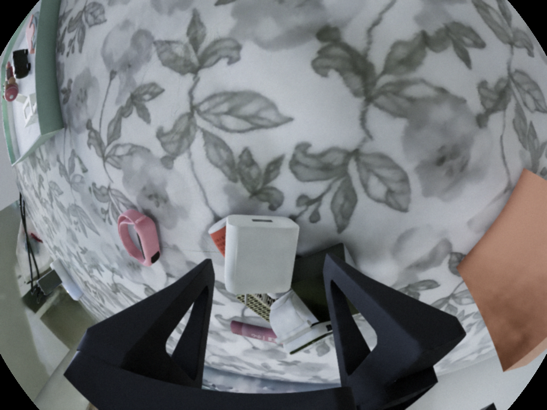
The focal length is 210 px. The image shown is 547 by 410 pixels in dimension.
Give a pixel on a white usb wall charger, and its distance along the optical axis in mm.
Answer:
[252, 244], 112 mm

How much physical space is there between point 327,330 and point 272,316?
0.128ft

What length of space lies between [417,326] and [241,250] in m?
0.090

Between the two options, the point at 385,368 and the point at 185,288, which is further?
the point at 185,288

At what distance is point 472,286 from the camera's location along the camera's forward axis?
4.04 inches

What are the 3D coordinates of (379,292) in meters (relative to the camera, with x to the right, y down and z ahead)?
(0.035, 0.029, 0.061)

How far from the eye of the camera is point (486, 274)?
9.3 centimetres

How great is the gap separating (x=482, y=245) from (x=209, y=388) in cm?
45.6

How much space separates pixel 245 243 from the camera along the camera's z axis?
111 millimetres

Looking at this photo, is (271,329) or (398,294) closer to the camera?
(398,294)

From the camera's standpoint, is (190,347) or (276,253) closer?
(190,347)

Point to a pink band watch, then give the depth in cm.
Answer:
(149,242), 16.5 cm

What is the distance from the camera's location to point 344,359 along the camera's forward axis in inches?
2.92

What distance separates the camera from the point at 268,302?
169 mm

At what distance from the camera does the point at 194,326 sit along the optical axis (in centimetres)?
8.6

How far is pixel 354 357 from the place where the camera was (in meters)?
0.074

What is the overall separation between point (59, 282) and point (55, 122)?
43.7 cm

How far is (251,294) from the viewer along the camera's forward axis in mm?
163

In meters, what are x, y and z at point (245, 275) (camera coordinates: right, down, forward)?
(-0.015, 0.039, 0.115)
